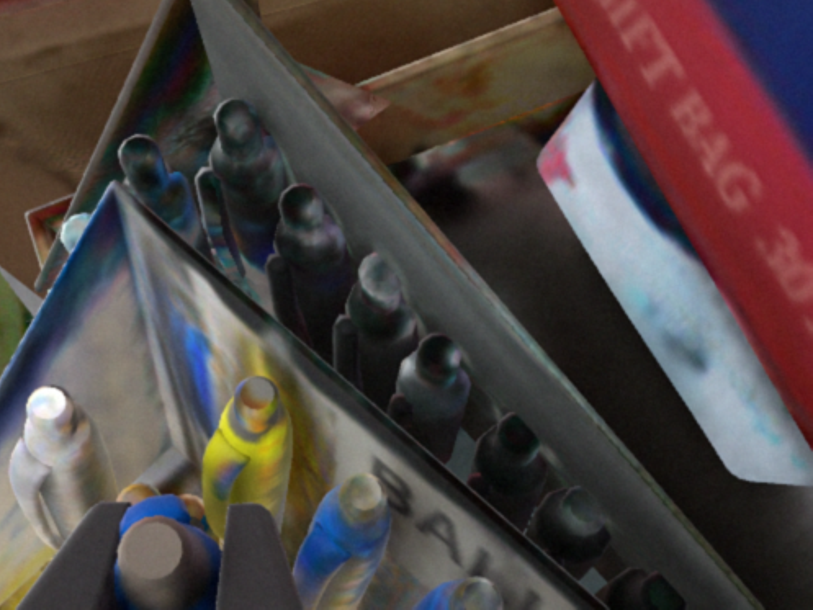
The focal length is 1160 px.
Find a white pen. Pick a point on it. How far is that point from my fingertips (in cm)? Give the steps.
Where the fingertips would meet: at (185, 552), depth: about 9.9 cm
White pen: at (69, 468), depth: about 13.6 cm
Forward = object depth - fingertip depth = 13.6 - 9.9 = 3.7 cm
Right of the fingertips: about -1.7 cm
Down from the fingertips: about -0.1 cm
Distance = sqrt(forward^2 + right^2 + down^2) = sqrt(3.7^2 + (-1.7)^2 + (-0.1)^2) = 4.1 cm
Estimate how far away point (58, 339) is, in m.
0.154
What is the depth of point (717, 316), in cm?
21.0
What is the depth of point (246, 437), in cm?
13.4
